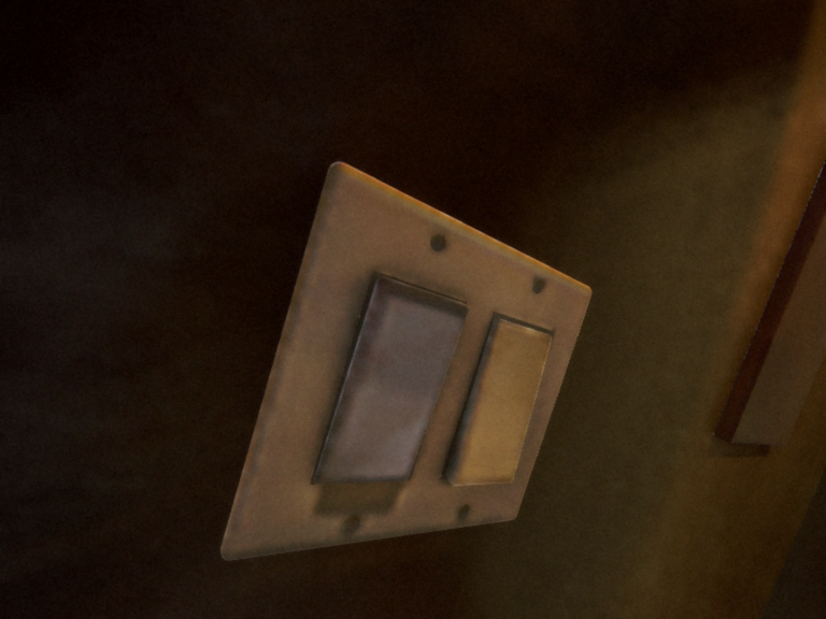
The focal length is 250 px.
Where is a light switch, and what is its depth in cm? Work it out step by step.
Location: (394, 396)
Opposite edges: (360, 482), (424, 290)
Size in the image = √((424 − 360)² + (482 − 290)²) = 202 px
True size ≈ 6.2 cm
Distance from the camera = focal length × true size / size in the image = 250 × 6.2 / 202 = 7.7 cm
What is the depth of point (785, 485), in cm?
39.2
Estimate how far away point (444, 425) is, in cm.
9.0
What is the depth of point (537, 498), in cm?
13.5
